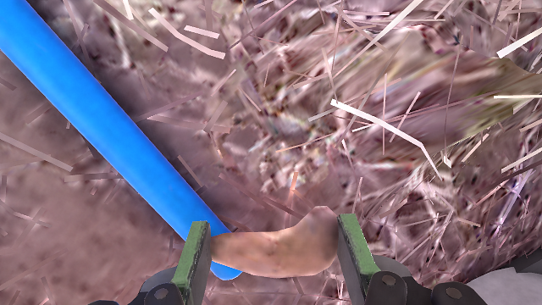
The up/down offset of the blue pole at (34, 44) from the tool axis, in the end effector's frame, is 85 millimeters up.
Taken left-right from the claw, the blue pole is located 123 millimeters left.
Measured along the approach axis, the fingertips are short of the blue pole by 43 millimeters.
